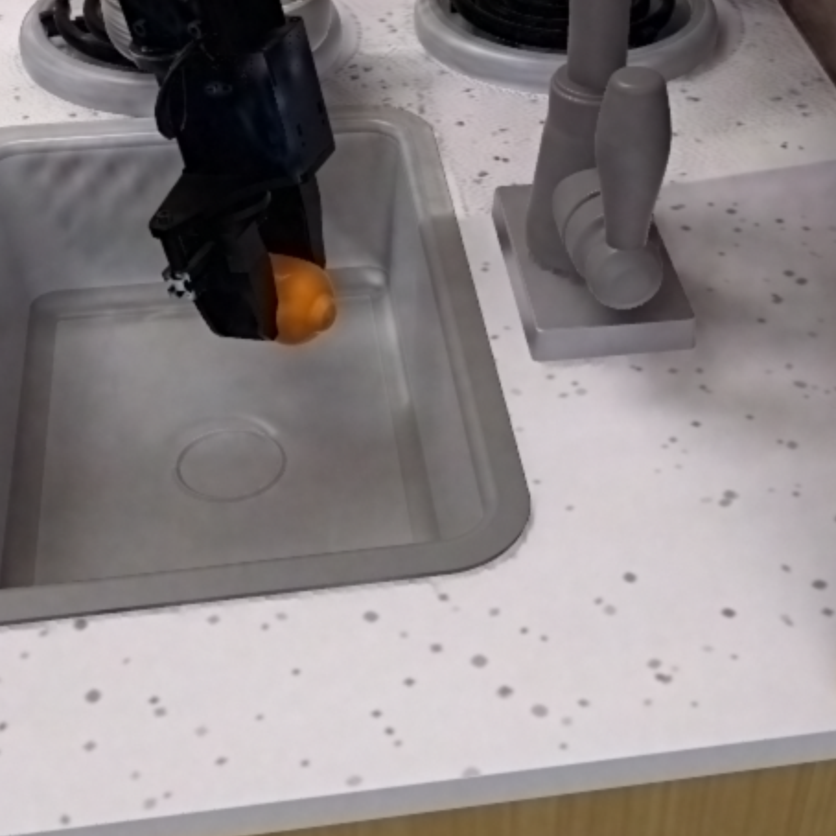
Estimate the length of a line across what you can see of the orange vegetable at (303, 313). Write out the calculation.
Real size ≈ 3.1 cm
Endpoints: (302, 259), (305, 344)
Apparent size = √((305 - 302)² + (344 - 259)²) = 85 px
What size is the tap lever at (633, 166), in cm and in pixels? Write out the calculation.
Real size ≈ 5.5 cm
Endpoints: (633, 66), (633, 249)
Apparent size = 249 - 66 = 183 px
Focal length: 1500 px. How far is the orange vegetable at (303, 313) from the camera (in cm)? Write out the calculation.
Distance = focal length · real size / apparent size = 1500 · 3.1 / 85 = 54.7 cm
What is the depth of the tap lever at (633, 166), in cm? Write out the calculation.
Distance = focal length · real size / apparent size = 1500 · 5.5 / 183 = 45.1 cm
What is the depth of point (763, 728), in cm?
37.7
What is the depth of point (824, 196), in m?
0.570
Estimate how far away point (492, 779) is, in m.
0.365
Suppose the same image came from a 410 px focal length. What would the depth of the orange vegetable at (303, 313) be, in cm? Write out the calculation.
Distance = focal length · real size / apparent size = 410 · 3.1 / 85 = 15.0 cm
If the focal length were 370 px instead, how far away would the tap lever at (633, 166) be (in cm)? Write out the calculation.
Distance = focal length · real size / apparent size = 370 · 5.5 / 183 = 11.1 cm
